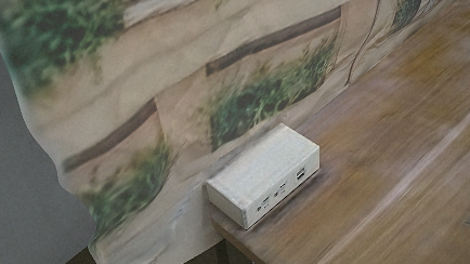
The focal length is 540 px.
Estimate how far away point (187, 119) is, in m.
0.585
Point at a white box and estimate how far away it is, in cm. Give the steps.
Position in the image: (285, 160)
Edge pixels: (220, 209), (305, 137)
Apparent size = √((305 − 220)² + (209 − 137)²) = 111 px
True size ≈ 14.7 cm
Depth = focal length × true size ÷ apparent size = 540 × 14.7 ÷ 111 = 71.5 cm
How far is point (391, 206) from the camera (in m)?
0.682
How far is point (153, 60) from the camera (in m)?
0.503
